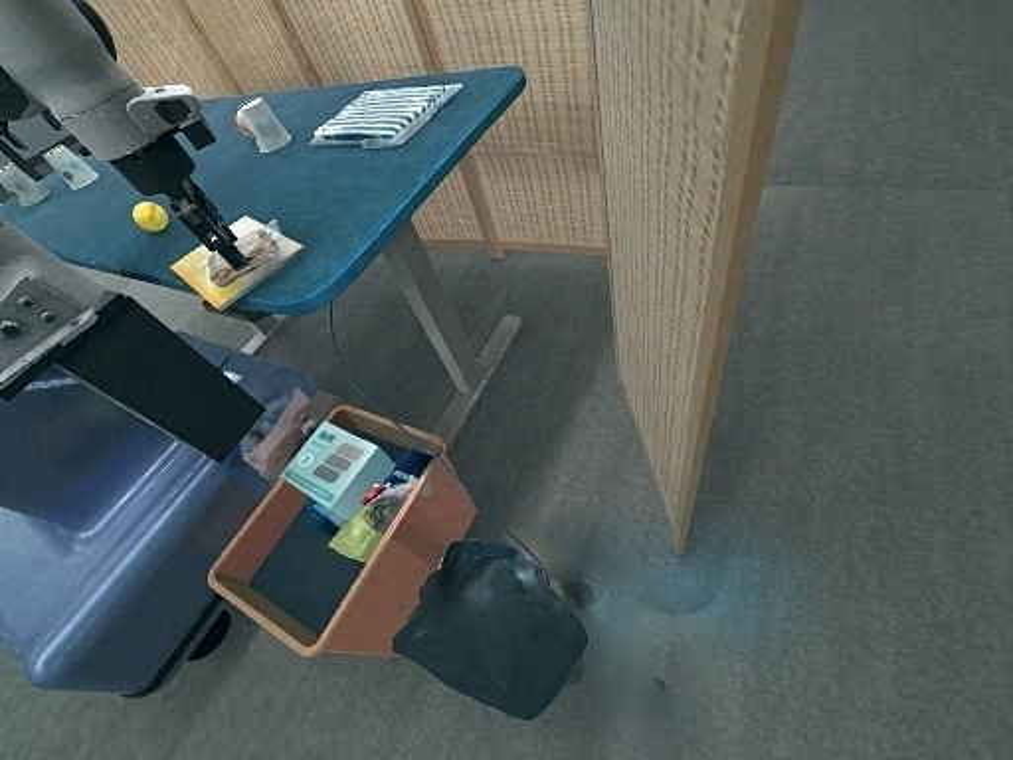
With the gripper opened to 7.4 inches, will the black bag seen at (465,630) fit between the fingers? No.
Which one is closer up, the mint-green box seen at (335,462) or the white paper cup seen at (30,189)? The mint-green box.
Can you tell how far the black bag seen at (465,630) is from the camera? 28.9 inches.
